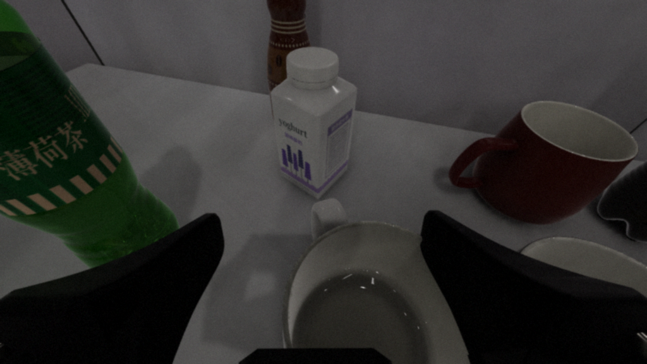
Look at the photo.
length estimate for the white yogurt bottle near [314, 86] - 12.7 cm
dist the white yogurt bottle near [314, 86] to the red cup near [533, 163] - 18.1 cm
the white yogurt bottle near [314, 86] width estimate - 7.1 cm
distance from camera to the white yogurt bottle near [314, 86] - 17.9 cm
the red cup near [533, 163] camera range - 19.6 cm
